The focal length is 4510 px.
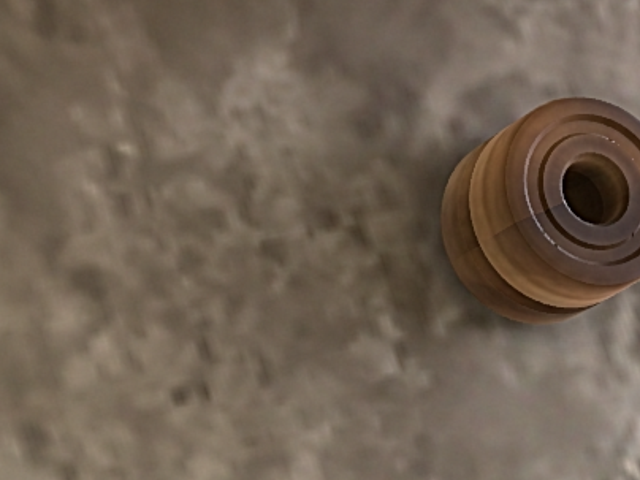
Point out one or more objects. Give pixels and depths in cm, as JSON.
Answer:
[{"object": "brown round spacer", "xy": [564, 213], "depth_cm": 74.5}]

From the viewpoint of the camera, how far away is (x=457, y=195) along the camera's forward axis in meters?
0.758

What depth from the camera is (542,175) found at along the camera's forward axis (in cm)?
74.5

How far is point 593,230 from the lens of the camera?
746 millimetres

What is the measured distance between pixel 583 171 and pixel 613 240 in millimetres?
16

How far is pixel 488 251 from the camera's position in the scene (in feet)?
2.462

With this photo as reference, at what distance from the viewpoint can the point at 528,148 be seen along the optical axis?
29.34 inches

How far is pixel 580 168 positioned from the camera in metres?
0.756

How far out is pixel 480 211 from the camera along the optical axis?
74.9cm

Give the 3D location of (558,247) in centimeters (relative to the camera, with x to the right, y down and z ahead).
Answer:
(3.9, 0.1, 74.3)

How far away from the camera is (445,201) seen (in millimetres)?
762

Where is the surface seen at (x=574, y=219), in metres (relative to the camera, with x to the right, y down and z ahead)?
(0.042, -0.003, 0.745)

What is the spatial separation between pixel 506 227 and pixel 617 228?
19 mm

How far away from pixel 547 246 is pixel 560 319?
0.025 m
